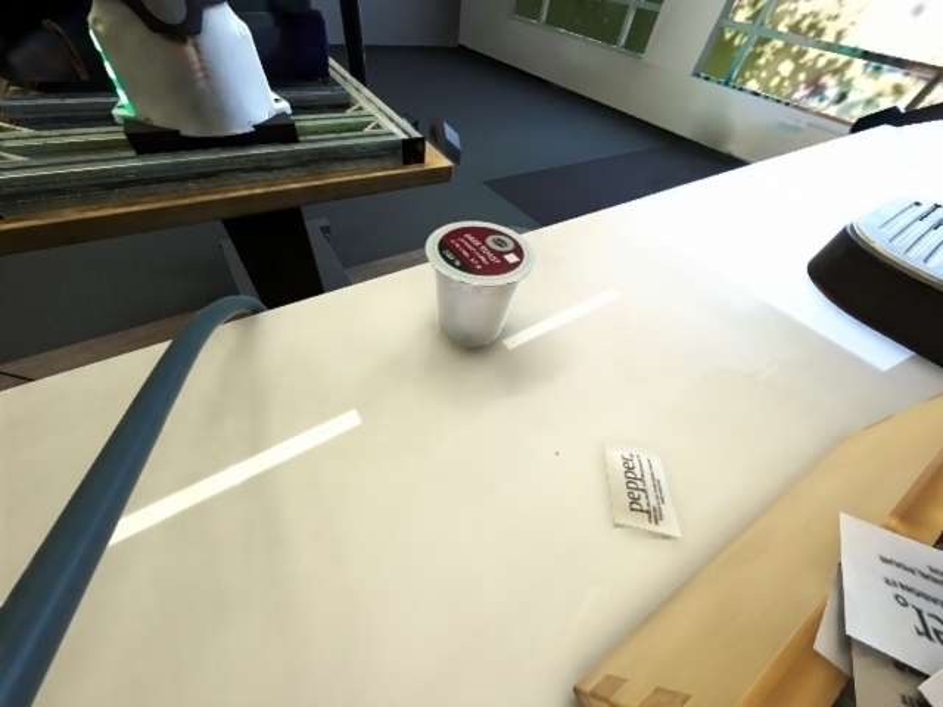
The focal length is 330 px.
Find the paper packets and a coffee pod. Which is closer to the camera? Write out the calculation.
Paper packets: pixel (896, 591), depth ~ 5.9 cm
Coffee pod: pixel (479, 304), depth ~ 14.9 cm
Depths: 5.9 < 14.9
Closer to the camera: paper packets
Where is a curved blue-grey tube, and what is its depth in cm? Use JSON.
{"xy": [34, 595], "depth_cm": 4.9}
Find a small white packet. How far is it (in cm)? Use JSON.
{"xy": [638, 508], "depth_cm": 12.9}
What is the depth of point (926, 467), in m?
0.085
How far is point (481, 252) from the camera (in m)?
0.148
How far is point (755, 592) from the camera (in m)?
0.080
